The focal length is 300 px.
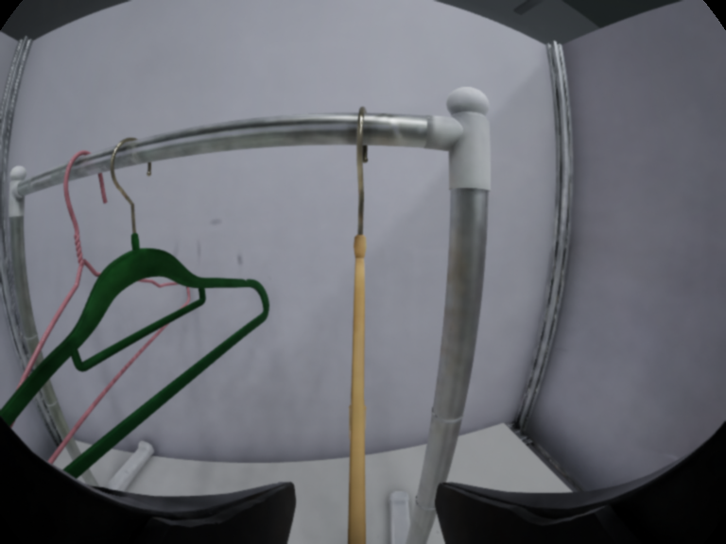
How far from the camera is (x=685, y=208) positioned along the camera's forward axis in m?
0.27

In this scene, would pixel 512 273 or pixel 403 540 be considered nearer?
pixel 403 540

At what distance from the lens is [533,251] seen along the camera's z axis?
22.00 inches

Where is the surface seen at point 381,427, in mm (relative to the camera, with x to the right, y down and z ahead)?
(38, 323, 566)

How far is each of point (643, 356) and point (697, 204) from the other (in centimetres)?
27.7

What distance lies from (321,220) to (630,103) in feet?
2.01

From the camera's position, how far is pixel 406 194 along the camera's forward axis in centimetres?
47.5

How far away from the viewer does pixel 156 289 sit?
41.4cm

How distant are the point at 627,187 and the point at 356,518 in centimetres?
62.1

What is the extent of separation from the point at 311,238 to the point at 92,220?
396mm

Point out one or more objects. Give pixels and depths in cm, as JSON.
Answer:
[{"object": "green hanger", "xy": [100, 297], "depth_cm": 14.9}, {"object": "yellow hanger", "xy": [357, 357], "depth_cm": 12.1}, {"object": "pink hanger", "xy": [50, 328], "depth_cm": 13.5}, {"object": "clothes rack", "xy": [417, 132], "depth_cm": 14.6}]

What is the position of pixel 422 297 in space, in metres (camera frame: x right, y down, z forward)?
(0.104, 0.046, 0.520)

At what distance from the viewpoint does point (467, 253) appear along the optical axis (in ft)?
0.51

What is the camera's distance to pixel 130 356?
1.385 ft

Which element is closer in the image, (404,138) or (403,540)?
(404,138)

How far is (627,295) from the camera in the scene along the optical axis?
0.40 meters

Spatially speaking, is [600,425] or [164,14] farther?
[600,425]

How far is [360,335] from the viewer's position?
4.99 inches
